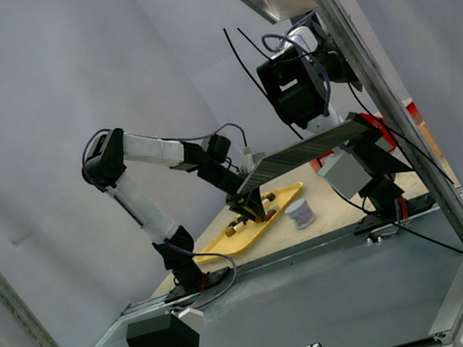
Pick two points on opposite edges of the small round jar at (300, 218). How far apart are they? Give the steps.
Real span ≈ 5.6 cm
Edge pixels: (293, 224), (312, 210)
Span in pixels = √((312 - 293)² + (224 - 210)²) = 24 px
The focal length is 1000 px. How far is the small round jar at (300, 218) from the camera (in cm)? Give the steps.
Depth = focal length × real span / span in pixels = 1000 × 5.6 / 24 = 233.3 cm
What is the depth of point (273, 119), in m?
3.087
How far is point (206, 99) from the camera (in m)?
3.156
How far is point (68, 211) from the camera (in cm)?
262.4
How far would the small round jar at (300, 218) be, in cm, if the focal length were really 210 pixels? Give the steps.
Depth = focal length × real span / span in pixels = 210 × 5.6 / 24 = 49.0 cm
